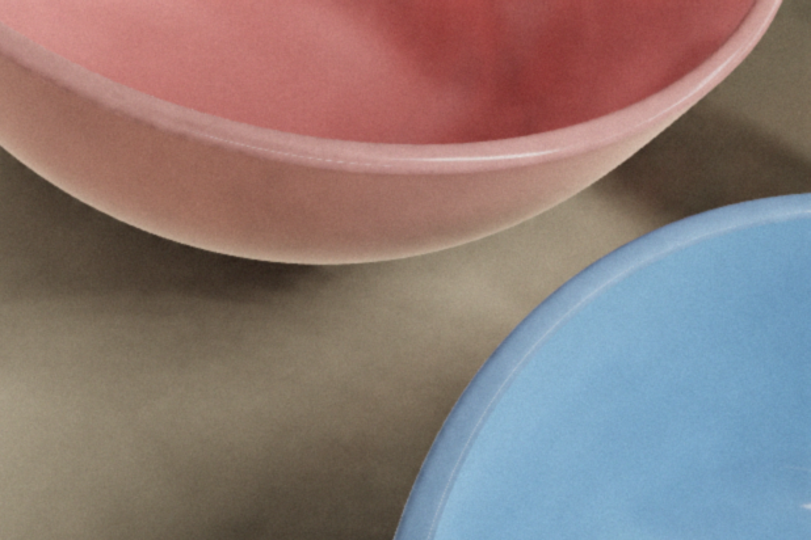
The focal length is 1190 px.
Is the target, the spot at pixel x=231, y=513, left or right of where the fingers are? left
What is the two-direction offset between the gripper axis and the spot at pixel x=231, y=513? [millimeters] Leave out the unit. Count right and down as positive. [-18, 24]
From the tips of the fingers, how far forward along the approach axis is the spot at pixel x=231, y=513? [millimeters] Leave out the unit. 53
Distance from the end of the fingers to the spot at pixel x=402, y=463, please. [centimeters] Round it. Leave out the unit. 7
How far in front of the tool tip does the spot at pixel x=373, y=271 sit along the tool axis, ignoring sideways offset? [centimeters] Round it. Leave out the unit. 9
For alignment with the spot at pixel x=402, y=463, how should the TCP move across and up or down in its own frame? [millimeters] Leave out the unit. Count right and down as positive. [6, 22]
